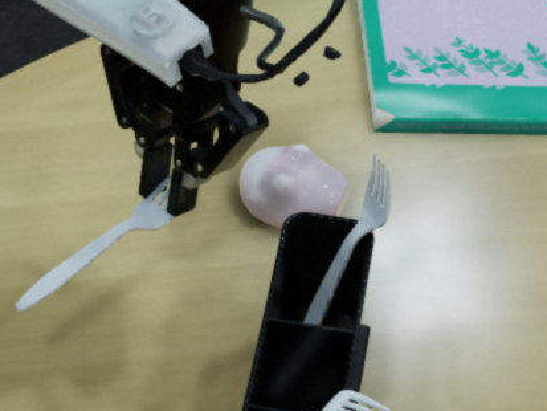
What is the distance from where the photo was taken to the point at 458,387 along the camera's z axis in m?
1.584

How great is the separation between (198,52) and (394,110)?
15.68 inches

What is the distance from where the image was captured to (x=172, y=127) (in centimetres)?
150.0

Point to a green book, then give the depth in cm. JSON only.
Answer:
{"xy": [454, 33], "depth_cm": 179.7}

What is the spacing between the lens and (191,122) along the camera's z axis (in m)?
1.507

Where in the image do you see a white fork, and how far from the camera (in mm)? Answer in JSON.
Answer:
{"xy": [149, 215], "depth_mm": 1546}

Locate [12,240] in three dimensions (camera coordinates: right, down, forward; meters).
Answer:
(-0.186, 0.025, 1.637)

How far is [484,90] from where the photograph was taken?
1757mm

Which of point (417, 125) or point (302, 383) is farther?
point (417, 125)

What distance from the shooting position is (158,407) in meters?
1.550

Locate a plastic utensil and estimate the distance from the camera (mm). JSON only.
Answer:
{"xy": [370, 210], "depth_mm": 1517}

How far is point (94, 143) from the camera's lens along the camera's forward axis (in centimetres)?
170.7

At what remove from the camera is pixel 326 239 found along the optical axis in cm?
154.2

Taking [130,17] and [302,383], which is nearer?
[130,17]

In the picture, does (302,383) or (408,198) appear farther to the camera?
(408,198)

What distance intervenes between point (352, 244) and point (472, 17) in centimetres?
35.5

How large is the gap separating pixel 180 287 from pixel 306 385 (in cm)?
15.4

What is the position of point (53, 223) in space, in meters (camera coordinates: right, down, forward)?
(-0.158, 0.013, 1.651)

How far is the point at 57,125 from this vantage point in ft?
5.631

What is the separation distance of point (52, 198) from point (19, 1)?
527 millimetres
